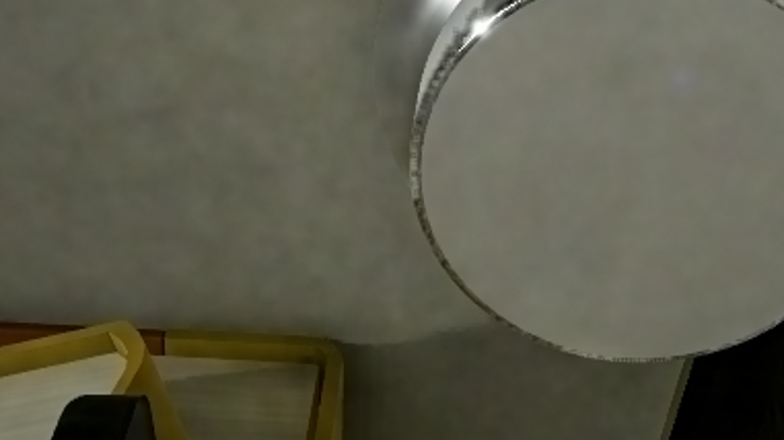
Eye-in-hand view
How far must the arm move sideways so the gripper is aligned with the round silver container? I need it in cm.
0.7 right

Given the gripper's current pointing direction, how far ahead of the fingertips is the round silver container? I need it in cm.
4.9

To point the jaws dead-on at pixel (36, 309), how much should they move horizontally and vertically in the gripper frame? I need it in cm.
10.5 left, 7.8 down

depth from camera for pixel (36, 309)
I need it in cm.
29.4

